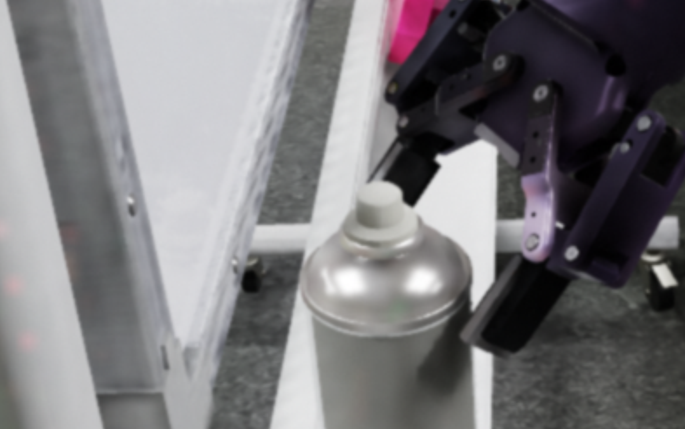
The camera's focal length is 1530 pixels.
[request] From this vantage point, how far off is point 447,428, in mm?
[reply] 592 mm
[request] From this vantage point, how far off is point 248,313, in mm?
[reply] 1907 mm
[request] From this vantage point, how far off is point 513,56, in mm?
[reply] 577 mm
